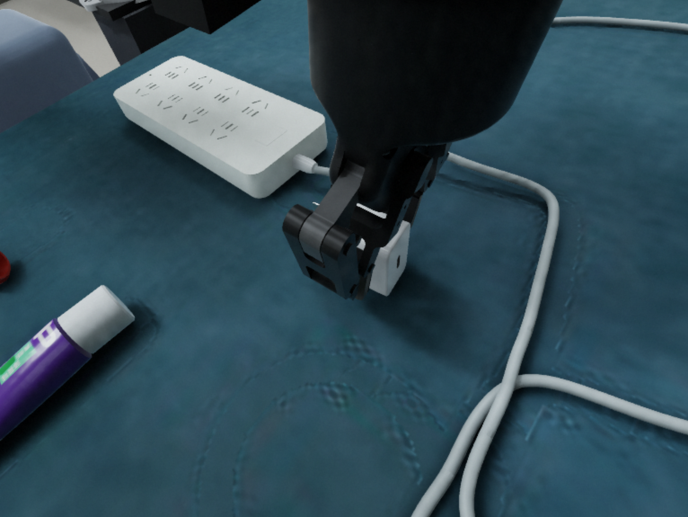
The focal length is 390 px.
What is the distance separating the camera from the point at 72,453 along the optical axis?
0.690 ft

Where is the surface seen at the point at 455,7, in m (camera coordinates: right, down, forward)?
(0.025, -0.058, 0.091)

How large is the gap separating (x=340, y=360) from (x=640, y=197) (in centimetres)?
24.6

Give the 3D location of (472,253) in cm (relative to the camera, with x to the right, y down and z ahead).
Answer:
(8.7, -0.4, 27.5)

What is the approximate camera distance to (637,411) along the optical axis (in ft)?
0.67

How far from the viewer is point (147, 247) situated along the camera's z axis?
0.30m

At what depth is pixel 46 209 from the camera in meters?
0.33

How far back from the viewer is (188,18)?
120 millimetres

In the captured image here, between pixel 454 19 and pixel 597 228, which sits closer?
pixel 454 19

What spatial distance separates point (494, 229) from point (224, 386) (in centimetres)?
21.1

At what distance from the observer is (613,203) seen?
0.29m

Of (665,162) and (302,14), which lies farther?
(302,14)

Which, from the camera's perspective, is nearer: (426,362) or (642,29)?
(426,362)

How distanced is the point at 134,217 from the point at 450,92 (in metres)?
0.29

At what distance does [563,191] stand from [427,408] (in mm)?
197

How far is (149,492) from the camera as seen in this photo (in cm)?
19.8

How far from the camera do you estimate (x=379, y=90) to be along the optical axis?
113mm

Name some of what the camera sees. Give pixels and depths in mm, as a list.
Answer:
- power strip cord (480, 410): 208 mm
- white power strip (206, 122): 341 mm
